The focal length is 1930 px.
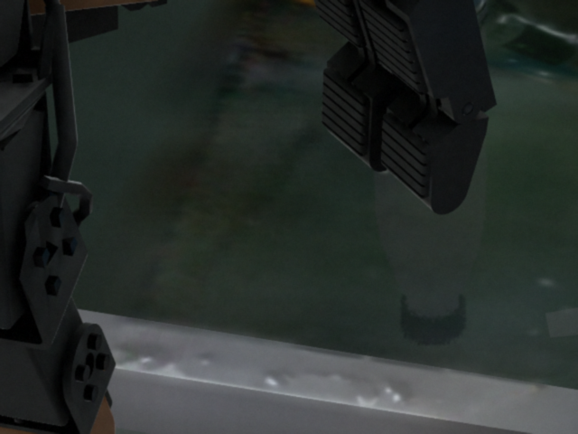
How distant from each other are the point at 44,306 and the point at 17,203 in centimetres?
2.3

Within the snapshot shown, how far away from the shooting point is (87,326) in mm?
423

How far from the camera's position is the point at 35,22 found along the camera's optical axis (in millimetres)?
501

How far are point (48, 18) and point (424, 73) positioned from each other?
5.74 inches

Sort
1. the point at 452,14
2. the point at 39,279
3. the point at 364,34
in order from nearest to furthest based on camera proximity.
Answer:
the point at 39,279 < the point at 452,14 < the point at 364,34

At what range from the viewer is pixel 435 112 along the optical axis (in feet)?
1.736

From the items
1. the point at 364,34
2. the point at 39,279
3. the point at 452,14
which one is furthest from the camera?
the point at 364,34

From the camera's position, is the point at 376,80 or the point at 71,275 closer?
the point at 71,275

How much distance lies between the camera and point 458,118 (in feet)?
1.711

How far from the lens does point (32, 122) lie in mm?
383

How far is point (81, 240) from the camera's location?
405 millimetres

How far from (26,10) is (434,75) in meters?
0.151

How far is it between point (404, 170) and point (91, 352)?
0.463ft

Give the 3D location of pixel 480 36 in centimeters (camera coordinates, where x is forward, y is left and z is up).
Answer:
(50.9, -5.0, 4.8)

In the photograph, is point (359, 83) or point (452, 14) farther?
point (359, 83)

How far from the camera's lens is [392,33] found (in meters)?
0.502

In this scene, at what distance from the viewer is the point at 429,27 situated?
497 mm

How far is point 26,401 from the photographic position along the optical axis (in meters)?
0.425

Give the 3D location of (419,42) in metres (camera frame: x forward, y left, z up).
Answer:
(0.498, -0.034, 0.045)

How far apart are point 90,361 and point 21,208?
0.191ft

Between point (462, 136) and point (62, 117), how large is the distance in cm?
16.9

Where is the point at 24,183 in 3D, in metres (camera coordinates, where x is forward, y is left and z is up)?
(0.383, 0.052, 0.007)

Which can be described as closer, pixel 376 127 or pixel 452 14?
pixel 452 14
